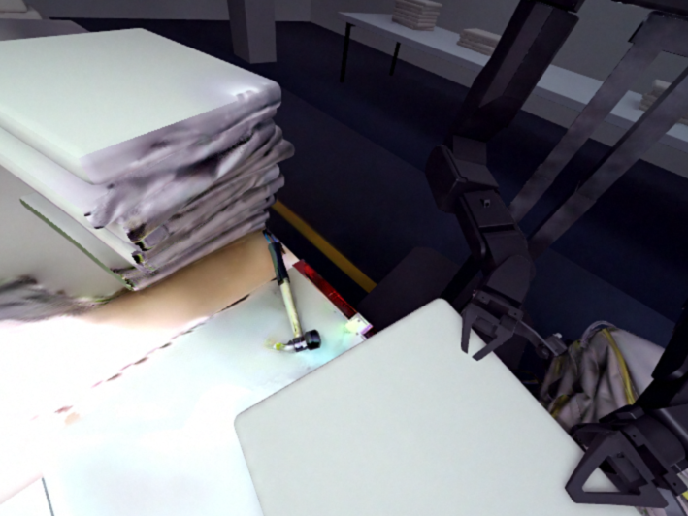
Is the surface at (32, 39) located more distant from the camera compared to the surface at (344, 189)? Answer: no
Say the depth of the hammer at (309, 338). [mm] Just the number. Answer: 465
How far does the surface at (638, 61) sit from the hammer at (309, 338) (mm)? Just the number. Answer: 739
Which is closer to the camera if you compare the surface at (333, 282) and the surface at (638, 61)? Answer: surface at (638, 61)
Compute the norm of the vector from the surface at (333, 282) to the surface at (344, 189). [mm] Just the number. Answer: 867
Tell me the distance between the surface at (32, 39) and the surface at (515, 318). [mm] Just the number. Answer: 848
